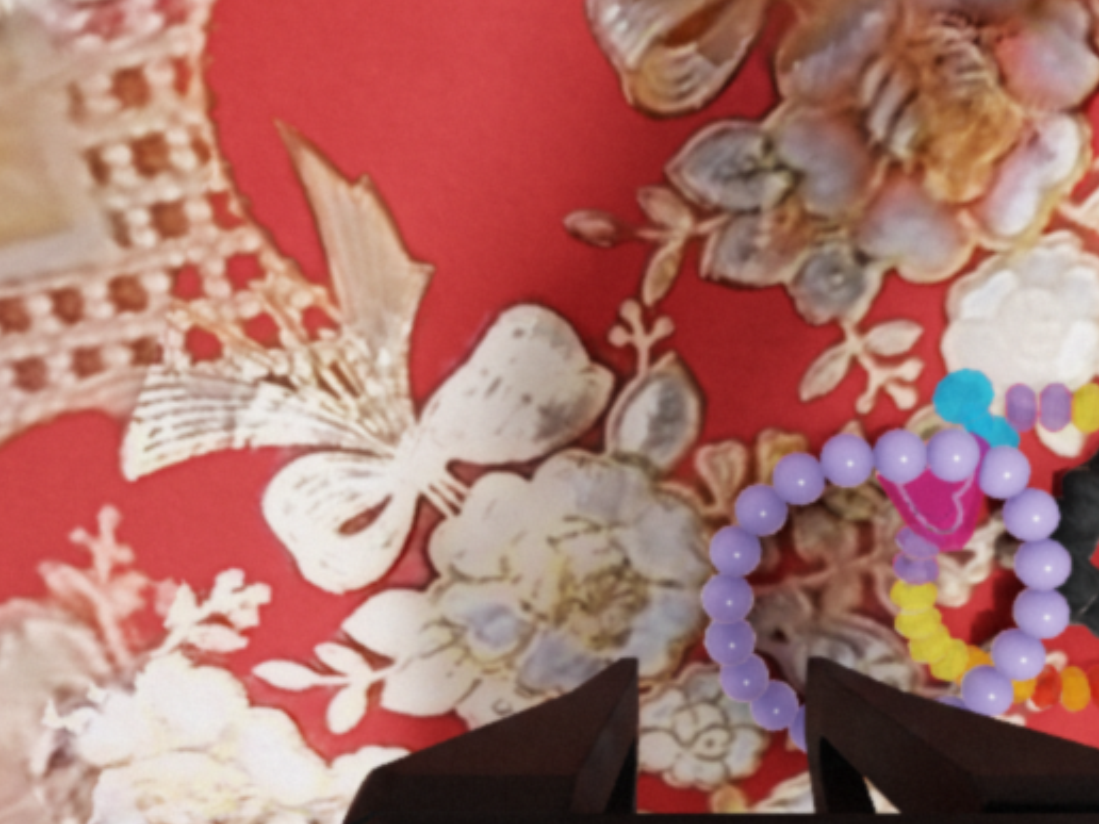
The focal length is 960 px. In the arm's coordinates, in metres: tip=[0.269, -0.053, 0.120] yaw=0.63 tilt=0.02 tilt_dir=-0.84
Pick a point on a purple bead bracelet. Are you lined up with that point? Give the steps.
Purple bead bracelet: pixel (950, 465)
Going straight down, the gripper lands at: (712, 605)
Error right in the picture: about 0.041 m
Error up in the picture: about 0.034 m
Picture right, in the arm's axes = (cos(yaw), sin(yaw)) = (cos(0.63), sin(0.63)) = (0.808, 0.589)
Picture up, in the arm's axes = (-sin(yaw), cos(yaw)) = (-0.589, 0.808)
Move = error right * picture right + error up * picture up = 0.041 * (0.808, 0.589) + 0.034 * (-0.589, 0.808) = (0.013, 0.052) m
Target = tip + move = (0.269, -0.053) + (0.013, 0.052) = (0.282, -0.001) m
Length of the move = sqrt(0.013^2 + 0.052^2) = 0.054 m
Lined up (within 0.02 m)? 0.054 >= 0.02, so no
